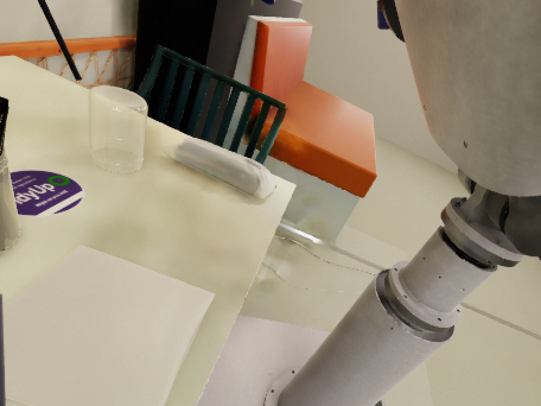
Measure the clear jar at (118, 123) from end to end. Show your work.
True size ≈ 15.8 cm
Opposite edges: (118, 87), (118, 173)
Size in the image = 173 - 87 = 86 px
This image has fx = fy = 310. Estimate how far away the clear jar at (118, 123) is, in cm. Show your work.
Distance from the camera = focal length * true size / size in the image = 310 * 15.8 / 86 = 57.0 cm
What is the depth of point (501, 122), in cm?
23.7
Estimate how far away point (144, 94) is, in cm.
111.3
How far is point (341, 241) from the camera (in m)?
2.12
